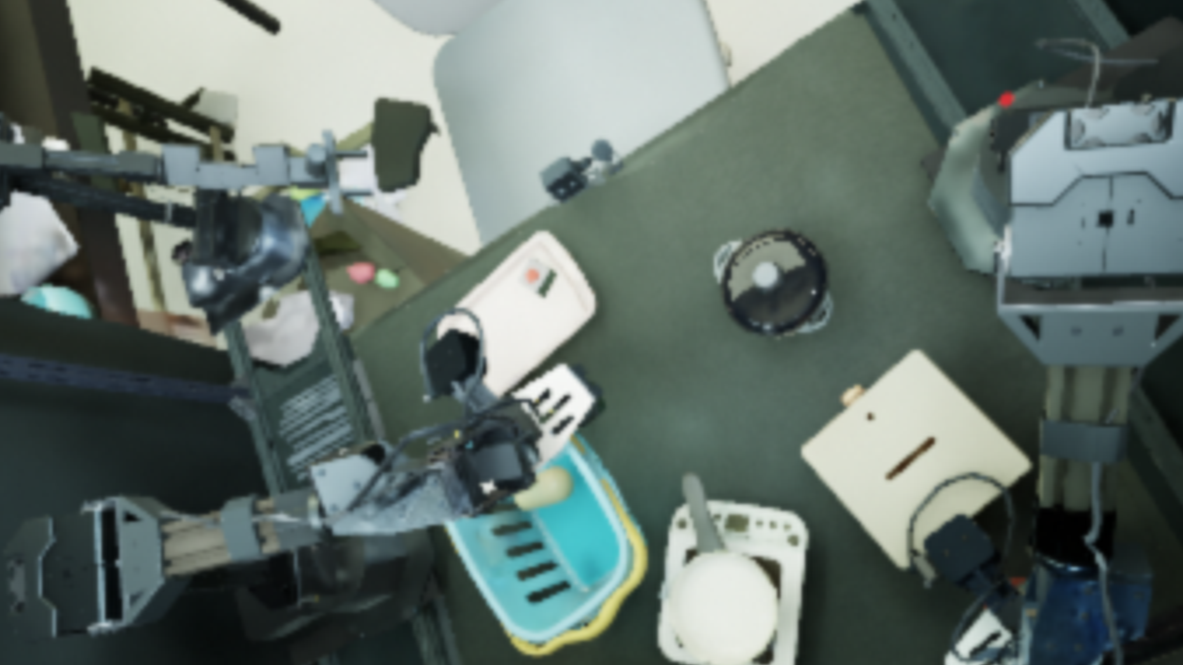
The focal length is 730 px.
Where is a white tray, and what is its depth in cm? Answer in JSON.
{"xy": [512, 337], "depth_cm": 97.9}
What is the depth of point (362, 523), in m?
0.542
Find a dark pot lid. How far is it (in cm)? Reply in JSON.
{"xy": [785, 292], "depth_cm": 77.8}
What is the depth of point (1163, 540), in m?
0.695
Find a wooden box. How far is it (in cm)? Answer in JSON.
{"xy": [950, 432], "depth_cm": 67.1}
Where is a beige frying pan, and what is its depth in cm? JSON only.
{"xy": [719, 600], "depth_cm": 80.3}
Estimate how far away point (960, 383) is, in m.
0.774
